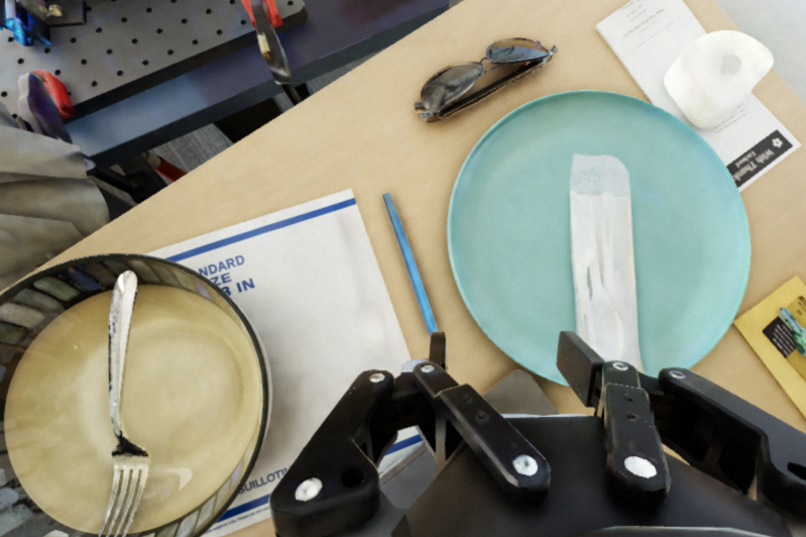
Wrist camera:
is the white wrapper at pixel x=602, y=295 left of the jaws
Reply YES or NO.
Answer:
NO
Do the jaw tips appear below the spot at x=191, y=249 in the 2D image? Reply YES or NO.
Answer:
YES
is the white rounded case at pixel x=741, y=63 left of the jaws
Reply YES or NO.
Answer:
NO
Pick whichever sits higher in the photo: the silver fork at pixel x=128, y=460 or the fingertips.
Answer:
the fingertips
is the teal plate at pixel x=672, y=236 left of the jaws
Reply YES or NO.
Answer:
NO
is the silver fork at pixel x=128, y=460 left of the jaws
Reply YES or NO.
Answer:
YES
